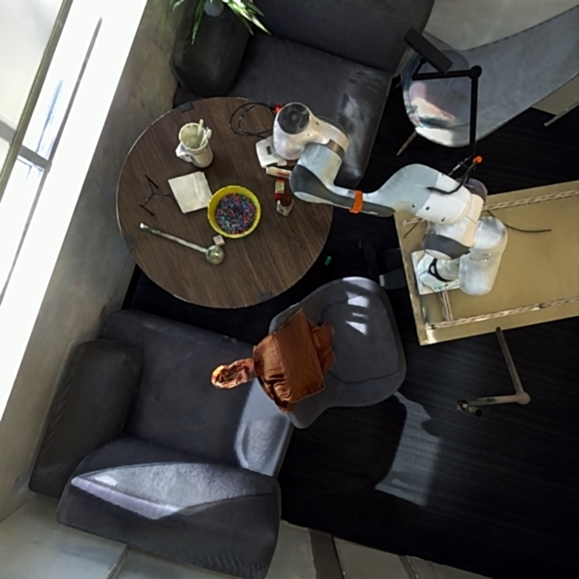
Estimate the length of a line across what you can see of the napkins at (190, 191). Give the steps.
Physical size ≈ 12.8 cm
Opposite edges: (186, 175), (196, 209)
Size in the image = √((196 − 186)² + (209 − 175)²) = 35 px
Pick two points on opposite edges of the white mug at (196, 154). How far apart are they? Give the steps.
Physical size ≈ 12.0 cm
Opposite edges: (177, 155), (212, 154)
Size in the image = √((212 − 177)² + (155 − 154)²) = 35 px
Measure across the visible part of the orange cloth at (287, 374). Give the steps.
Physical size ≈ 31.2 cm
Opposite edges: (262, 340), (304, 397)
Size in the image = √((304 − 262)² + (397 − 340)²) = 71 px
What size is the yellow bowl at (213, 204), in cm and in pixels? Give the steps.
Physical size ≈ 17.6 cm
Opposite edges: (207, 211), (260, 211)
Size in the image = 260 − 207 = 53 px
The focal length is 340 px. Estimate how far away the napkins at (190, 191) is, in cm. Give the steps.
Depth = focal length × physical size / size in the image = 340 × 12.8 / 35 = 124.3 cm
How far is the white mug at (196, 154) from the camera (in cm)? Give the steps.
Depth = focal length × physical size / size in the image = 340 × 12.0 / 35 = 116.6 cm
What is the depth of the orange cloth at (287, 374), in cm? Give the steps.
Depth = focal length × physical size / size in the image = 340 × 31.2 / 71 = 149.4 cm
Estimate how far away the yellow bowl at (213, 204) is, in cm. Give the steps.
Depth = focal length × physical size / size in the image = 340 × 17.6 / 53 = 112.9 cm
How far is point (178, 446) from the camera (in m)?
1.792
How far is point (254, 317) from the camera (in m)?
2.207
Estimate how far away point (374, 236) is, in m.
2.274
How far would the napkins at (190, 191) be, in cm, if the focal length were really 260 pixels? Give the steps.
Depth = focal length × physical size / size in the image = 260 × 12.8 / 35 = 95.1 cm
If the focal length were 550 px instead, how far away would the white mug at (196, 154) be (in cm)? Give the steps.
Depth = focal length × physical size / size in the image = 550 × 12.0 / 35 = 188.6 cm
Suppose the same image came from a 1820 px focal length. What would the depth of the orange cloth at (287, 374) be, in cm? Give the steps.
Depth = focal length × physical size / size in the image = 1820 × 31.2 / 71 = 799.8 cm
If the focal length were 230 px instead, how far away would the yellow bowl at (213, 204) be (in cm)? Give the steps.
Depth = focal length × physical size / size in the image = 230 × 17.6 / 53 = 76.4 cm
